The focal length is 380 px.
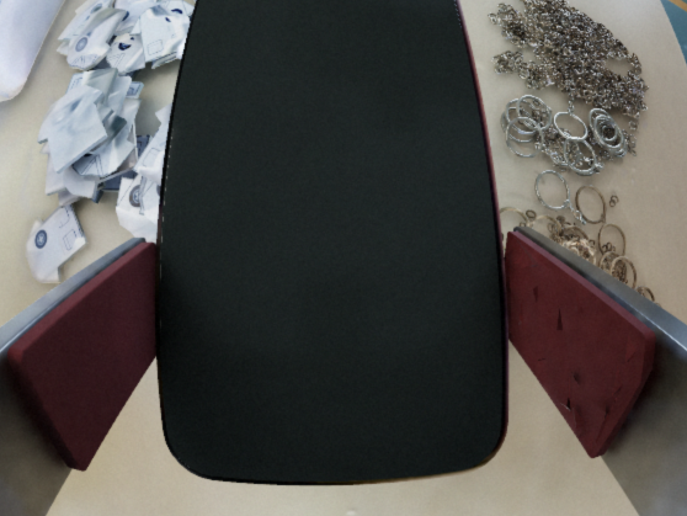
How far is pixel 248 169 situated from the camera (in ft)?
0.24

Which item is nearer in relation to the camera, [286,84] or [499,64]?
[286,84]

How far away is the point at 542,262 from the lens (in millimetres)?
58

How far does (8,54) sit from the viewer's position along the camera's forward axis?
0.549 ft

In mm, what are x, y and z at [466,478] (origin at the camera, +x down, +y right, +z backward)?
(124, 67, -178)

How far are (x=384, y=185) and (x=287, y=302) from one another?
1.15 inches

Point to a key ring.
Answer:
(537, 100)

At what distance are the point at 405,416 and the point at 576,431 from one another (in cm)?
3.2

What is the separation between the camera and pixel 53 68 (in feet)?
0.69

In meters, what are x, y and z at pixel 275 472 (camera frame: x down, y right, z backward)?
(0.042, -0.014, -0.065)

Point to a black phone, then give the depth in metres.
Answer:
(314, 127), 0.074 metres

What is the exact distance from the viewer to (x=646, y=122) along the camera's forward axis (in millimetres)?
214

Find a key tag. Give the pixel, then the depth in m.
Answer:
(44,235), 0.188 m

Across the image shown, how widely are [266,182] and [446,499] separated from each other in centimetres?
19.7

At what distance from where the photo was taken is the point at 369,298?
0.07 meters

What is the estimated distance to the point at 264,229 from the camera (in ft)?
0.23

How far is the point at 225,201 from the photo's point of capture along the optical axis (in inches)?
2.81

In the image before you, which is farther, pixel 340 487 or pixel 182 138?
pixel 340 487

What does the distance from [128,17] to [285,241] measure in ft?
0.83
